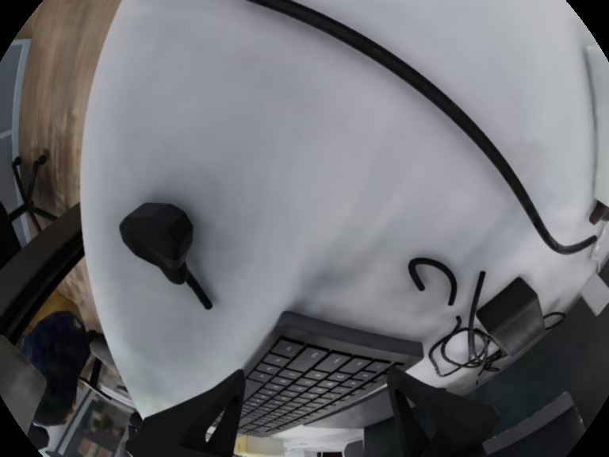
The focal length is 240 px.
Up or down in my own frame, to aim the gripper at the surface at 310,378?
down
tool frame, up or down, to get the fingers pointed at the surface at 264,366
down
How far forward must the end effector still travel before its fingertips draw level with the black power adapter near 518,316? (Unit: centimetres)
0.9 cm
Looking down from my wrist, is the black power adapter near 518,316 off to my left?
no
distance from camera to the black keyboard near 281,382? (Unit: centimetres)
18.2 cm
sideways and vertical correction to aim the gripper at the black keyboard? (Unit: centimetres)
2.8 cm to the left, then 5.5 cm down
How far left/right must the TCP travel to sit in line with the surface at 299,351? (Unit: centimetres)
1.1 cm to the left
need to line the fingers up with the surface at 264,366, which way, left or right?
left
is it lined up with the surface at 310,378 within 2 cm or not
no
